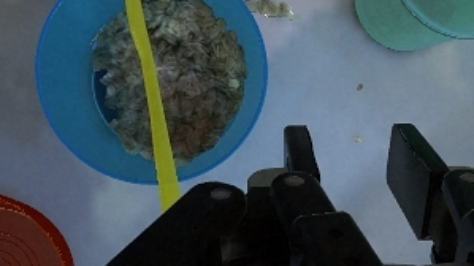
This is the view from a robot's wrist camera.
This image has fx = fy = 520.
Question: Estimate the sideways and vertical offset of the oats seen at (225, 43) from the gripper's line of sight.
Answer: 0.045 m left, 0.003 m up

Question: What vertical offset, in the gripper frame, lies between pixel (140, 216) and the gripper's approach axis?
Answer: 0.096 m down

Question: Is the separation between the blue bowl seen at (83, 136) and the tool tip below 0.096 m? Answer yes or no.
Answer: No

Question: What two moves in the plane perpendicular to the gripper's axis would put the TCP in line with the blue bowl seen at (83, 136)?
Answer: 0.124 m left, 0.041 m down

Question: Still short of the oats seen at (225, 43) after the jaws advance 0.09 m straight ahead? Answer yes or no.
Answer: Yes

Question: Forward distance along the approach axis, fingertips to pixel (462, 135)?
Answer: 0.152 m

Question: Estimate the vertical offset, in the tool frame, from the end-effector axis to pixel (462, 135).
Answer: 0.060 m down

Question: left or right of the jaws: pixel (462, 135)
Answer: Right

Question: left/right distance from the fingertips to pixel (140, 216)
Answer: 0.099 m left

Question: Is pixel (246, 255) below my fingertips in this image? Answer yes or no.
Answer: Yes

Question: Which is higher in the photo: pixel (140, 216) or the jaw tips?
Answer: The jaw tips

